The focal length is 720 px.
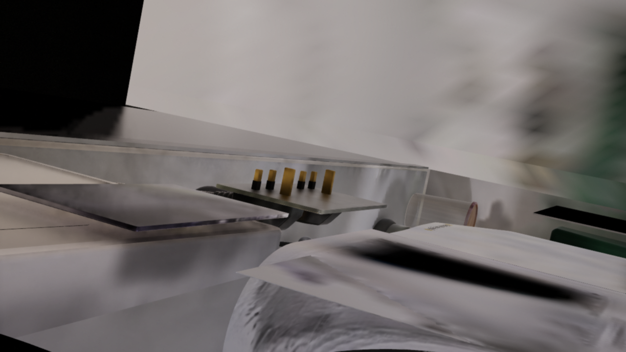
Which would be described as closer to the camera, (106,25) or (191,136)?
(191,136)

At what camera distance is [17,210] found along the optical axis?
31.7cm

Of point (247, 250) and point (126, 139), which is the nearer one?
point (247, 250)

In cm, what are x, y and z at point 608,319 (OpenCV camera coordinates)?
(12.4, 6.1, 30.1)

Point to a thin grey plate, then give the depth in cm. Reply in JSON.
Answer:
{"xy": [125, 198], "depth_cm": 36.4}

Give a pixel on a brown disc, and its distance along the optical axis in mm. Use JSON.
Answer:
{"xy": [468, 220], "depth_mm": 1541}

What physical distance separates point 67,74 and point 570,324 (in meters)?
1.72

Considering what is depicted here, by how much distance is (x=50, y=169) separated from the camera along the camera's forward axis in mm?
485

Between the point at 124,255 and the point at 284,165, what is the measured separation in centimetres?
69.6

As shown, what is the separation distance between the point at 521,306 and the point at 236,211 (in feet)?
0.55

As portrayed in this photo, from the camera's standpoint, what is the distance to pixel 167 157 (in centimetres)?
73.3

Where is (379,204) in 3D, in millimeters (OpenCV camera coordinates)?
(55, 24, 594)

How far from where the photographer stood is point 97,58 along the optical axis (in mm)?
1894

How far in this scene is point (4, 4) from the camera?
159.5 centimetres

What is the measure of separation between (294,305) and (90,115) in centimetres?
90.6

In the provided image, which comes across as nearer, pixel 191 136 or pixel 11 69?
pixel 191 136

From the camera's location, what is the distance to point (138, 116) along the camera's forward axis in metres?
1.40

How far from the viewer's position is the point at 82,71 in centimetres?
185.7

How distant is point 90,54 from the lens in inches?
73.55
